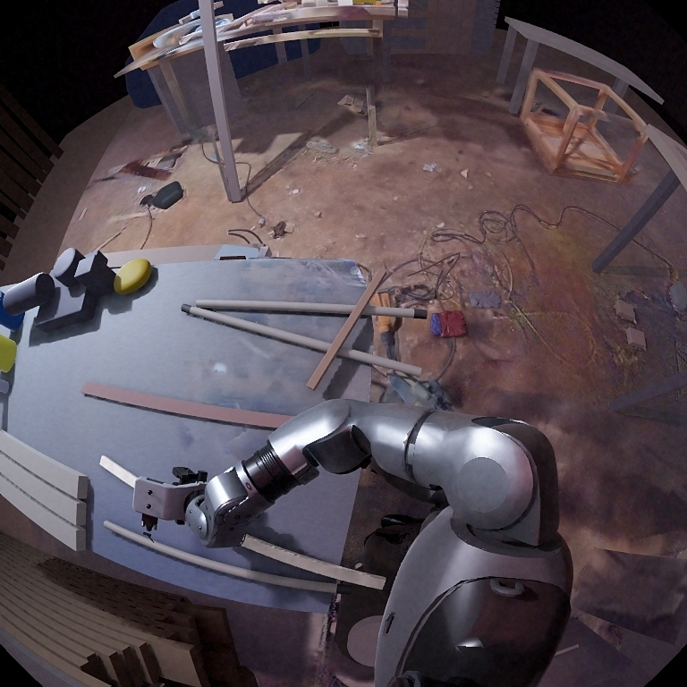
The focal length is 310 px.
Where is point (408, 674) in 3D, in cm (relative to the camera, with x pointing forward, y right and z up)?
(8.9, 3.2, -16.1)

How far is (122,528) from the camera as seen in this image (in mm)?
413

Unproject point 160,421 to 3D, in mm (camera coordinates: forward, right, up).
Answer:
(495, -334, -143)

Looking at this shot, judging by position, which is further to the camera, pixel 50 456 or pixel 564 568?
pixel 50 456

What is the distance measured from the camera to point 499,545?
166mm

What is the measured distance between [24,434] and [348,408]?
0.866 metres

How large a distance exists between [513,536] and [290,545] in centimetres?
37.5

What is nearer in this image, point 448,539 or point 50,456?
point 448,539

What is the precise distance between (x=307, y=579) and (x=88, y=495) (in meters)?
0.474

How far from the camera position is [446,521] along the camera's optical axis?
0.207 metres

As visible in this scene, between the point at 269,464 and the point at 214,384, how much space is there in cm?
27.3

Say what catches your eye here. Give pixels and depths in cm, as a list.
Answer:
- dusty-pink strip (253, 420): 48.2 cm
- pale dowel (217, 317): 54.6 cm
- white lath (307, 561): 39.5 cm
- purple-grey machine (77, 291): 56.2 cm

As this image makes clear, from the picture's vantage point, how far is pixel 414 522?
40.64 inches

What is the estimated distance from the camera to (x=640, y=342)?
1.133 m

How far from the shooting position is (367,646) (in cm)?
58.4

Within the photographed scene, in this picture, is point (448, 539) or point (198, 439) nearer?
point (448, 539)

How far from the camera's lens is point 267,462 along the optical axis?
29.7cm

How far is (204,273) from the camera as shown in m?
0.604
